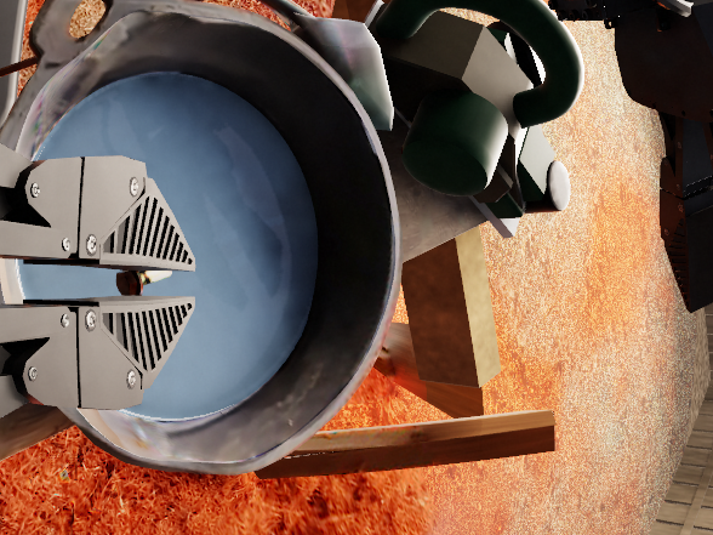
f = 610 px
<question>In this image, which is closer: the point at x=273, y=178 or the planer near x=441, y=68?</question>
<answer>the point at x=273, y=178</answer>
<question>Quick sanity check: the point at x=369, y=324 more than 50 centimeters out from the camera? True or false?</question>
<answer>false</answer>
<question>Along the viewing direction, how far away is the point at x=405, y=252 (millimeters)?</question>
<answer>approx. 527 millimeters</answer>
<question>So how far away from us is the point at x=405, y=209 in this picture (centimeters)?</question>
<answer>approx. 52.8 centimeters</answer>
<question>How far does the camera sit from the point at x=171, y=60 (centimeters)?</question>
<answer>approx. 30.7 centimeters</answer>
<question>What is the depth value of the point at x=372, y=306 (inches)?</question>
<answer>approx. 14.9 inches</answer>
